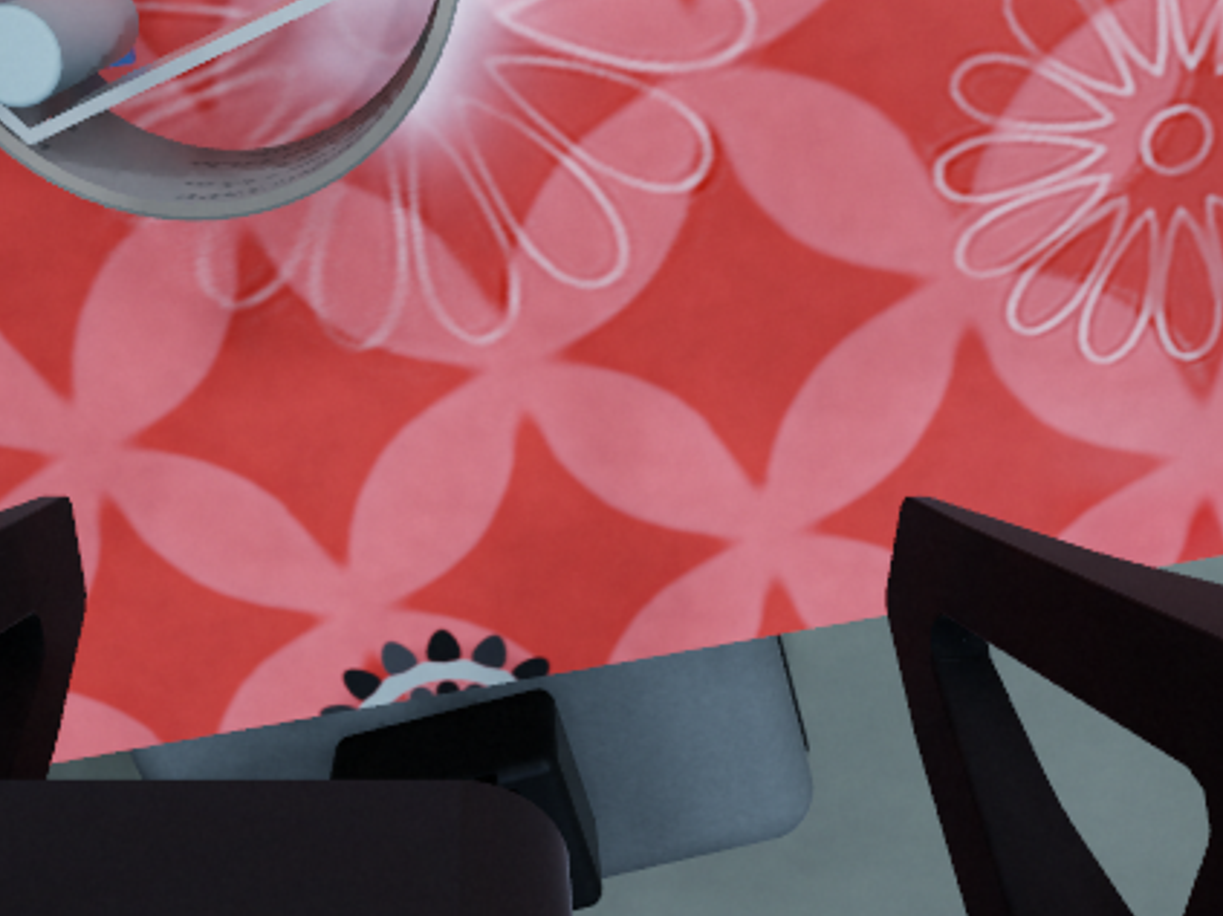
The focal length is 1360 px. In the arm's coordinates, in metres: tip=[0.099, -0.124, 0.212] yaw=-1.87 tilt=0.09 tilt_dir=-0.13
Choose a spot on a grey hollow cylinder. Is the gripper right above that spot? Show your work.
Grey hollow cylinder: at (70, 160)
Where the gripper would land: (491, 255)
Error right in the image ≈ -0.065 m
Error up in the image ≈ 0.027 m
Image right, in the arm's axes = (cos(yaw), sin(yaw)) = (cos(-1.87), sin(-1.87)) = (-0.295, -0.956)
Image up, in the arm's axes = (-sin(yaw), cos(yaw)) = (0.956, -0.295)
Move = error right × image right + error up × image up = -0.065 × (-0.295, -0.956) + 0.027 × (0.956, -0.295) = (0.045, 0.054) m
Target = tip + move = (0.099, -0.124) + (0.045, 0.054) = (0.144, -0.070) m
Length of the move = √(0.045² + 0.054²) = 0.070 m
Lined up (within 0.02 m)? 0.070 ≥ 0.02, so no
